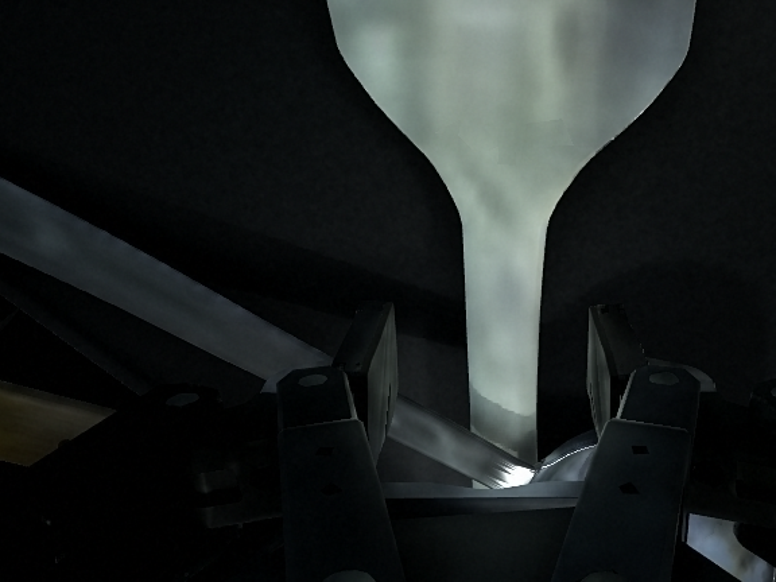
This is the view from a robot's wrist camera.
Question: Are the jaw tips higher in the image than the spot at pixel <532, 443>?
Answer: Yes.

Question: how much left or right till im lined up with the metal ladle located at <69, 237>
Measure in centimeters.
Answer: It's 11.4 cm to the left.

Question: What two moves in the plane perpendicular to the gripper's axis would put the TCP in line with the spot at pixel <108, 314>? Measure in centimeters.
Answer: The in-plane displacement from the gripper axis to the spot at pixel <108, 314> amounts to 11.3 cm to the left and 1.6 cm down.

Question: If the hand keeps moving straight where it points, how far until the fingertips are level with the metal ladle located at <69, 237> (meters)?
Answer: The metal ladle located at <69, 237> is 0.043 m ahead.

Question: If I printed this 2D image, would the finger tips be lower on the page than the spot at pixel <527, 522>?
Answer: No.

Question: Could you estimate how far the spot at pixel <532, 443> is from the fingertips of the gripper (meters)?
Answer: Distance is 0.061 m.

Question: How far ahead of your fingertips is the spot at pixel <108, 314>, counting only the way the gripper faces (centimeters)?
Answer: 5.4 cm.

